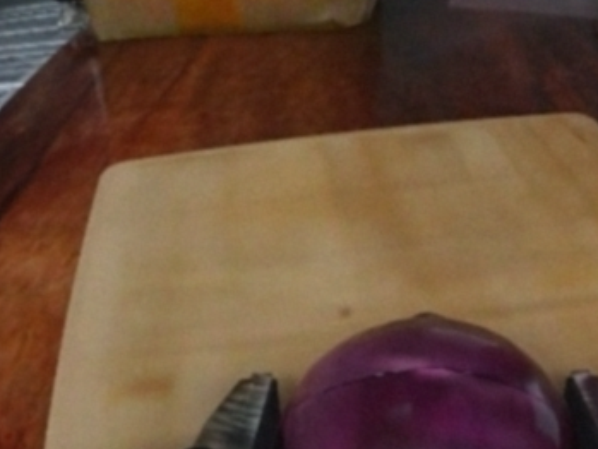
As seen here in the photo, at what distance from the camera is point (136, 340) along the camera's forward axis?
0.628 feet

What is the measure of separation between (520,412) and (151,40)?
1.367 feet

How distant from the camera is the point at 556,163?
25.3 cm

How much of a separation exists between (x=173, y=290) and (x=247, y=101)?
0.575 ft

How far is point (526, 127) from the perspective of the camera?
27.9 centimetres

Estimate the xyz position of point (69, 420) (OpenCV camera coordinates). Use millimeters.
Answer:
(-67, 55, 168)

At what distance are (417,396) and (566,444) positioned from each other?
0.118 feet

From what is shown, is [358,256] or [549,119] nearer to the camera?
[358,256]

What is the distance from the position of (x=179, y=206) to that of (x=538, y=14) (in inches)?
14.40

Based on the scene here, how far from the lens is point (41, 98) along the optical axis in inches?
15.41

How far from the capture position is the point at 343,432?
0.12 m

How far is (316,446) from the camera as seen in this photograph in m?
0.12

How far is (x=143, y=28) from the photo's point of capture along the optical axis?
45.7 cm

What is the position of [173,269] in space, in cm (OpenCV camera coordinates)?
(-4.4, 1.6, 21.7)

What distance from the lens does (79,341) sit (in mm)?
192

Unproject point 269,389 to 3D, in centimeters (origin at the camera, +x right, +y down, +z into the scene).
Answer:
(-0.7, 3.8, 14.4)

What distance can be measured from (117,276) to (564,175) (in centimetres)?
18.1

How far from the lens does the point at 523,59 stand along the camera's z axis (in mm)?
392

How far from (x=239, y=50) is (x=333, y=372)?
33.3 cm
